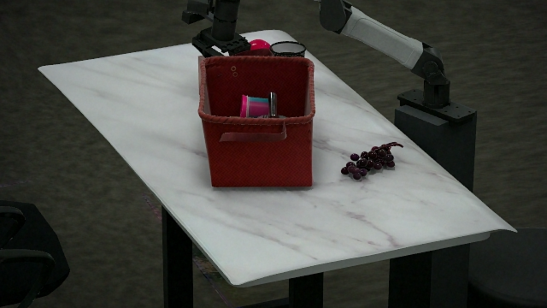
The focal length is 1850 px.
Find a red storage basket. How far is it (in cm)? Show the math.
Position in the image: (242, 144)
Opposite edges: (199, 117), (312, 117)
Size in the image = 312 - 199 = 113 px
Physical size ≈ 24.1 cm
Distance from the camera = focal length * physical size / size in the image = 1850 * 24.1 / 113 = 394.6 cm
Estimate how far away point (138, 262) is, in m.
5.269
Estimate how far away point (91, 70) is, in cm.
466.6
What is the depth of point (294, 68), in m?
4.276
